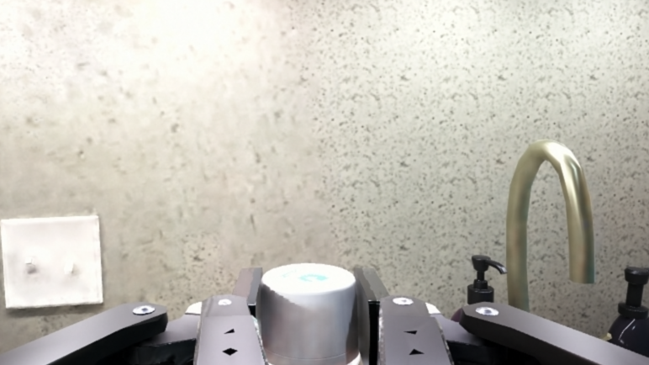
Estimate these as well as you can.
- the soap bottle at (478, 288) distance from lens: 62.8 centimeters
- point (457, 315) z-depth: 63.6 centimeters
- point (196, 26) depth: 62.5 centimeters
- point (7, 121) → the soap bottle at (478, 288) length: 62.1 centimeters
